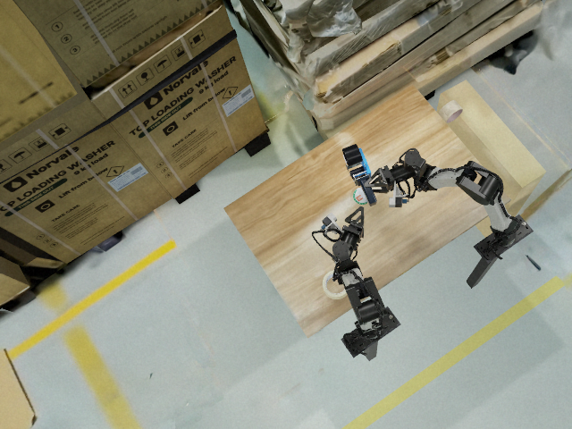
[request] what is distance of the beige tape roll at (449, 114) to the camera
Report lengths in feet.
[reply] 8.5 feet.
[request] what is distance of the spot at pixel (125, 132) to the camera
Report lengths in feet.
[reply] 8.7 feet.
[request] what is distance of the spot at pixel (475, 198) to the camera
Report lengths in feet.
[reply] 7.1 feet.
